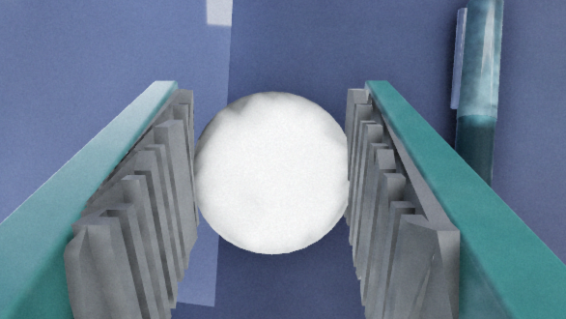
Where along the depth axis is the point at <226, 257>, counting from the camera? Relative to the camera, the point at <226, 257> sits at a depth of 0.107 metres.
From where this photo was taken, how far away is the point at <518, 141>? In camera coordinates, the point at <518, 141> has a depth of 0.111 metres.
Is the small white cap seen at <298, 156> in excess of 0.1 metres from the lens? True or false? false
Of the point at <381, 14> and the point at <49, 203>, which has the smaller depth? Out of the point at <381, 14> and the point at <49, 203>, closest to the camera is the point at <49, 203>.
